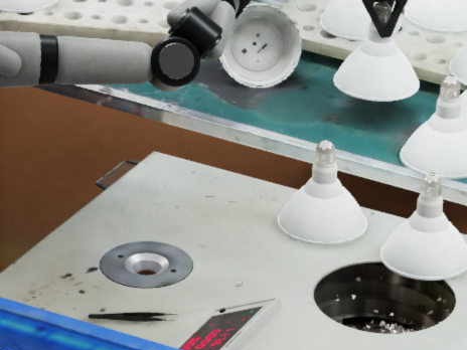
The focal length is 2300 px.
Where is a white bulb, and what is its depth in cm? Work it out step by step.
Position in the image: (363, 75)
Edge pixels: (351, 52), (413, 94)
Size in pixels = sqrt((413 - 351)^2 + (94 - 52)^2) = 75 px
Real size: about 10.3 cm
Distance = focal length * real size / size in pixels = 2300 * 10.3 / 75 = 315.9 cm
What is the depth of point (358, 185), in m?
4.700
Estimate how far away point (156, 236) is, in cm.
302.6
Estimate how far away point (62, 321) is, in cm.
256.2
